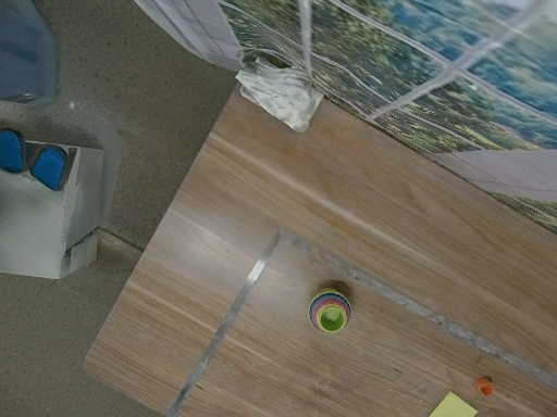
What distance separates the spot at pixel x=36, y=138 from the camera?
1.63 m

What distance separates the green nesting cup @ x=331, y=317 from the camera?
0.77 m

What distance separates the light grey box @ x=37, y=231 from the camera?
1.38 m

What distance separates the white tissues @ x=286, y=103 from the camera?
0.71 m

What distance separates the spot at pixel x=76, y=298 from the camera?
1.70 m

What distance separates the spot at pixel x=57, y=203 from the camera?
1.37 m

